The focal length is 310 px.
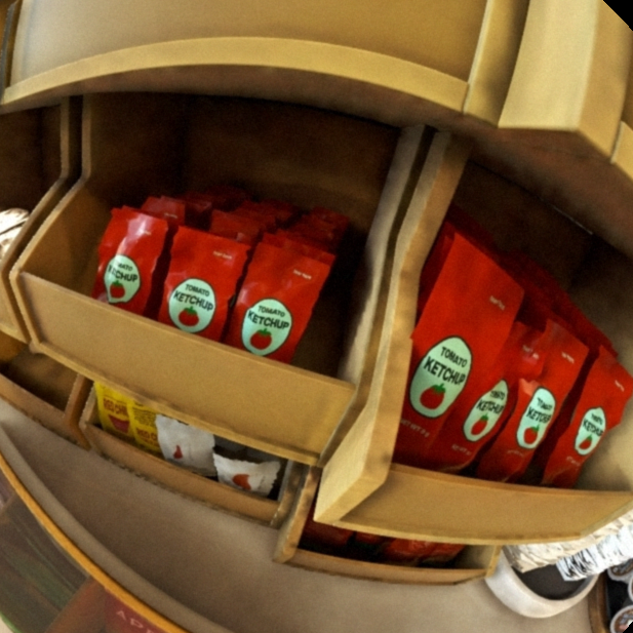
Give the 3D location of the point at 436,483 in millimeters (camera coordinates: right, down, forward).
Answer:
(35, 47, 73)

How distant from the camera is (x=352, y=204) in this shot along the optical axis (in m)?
0.21

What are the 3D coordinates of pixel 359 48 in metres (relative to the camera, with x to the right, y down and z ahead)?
(0.009, -0.053, 0.044)

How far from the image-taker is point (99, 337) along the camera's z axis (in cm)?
10.3

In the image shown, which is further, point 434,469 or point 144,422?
point 144,422

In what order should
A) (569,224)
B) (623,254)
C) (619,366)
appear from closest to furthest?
1. (619,366)
2. (623,254)
3. (569,224)

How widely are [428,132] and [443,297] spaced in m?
0.06

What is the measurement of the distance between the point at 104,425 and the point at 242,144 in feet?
0.77

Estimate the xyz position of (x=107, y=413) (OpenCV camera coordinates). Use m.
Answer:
(-0.152, 0.070, 0.178)

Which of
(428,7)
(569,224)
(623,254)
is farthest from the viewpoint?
(569,224)

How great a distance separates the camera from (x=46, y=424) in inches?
7.40

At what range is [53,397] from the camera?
8.29 inches

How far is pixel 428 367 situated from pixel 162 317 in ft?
0.35

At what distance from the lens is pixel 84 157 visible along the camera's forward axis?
0.377 ft

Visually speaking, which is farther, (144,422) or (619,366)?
(144,422)

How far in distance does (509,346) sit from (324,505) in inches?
3.28

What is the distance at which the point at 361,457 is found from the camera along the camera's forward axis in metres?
0.07

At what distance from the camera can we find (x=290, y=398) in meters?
0.10

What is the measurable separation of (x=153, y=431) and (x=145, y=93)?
0.22 m

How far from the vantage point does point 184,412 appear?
115 millimetres

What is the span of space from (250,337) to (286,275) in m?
0.03

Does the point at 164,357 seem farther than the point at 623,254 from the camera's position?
No

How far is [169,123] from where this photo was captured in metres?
0.17
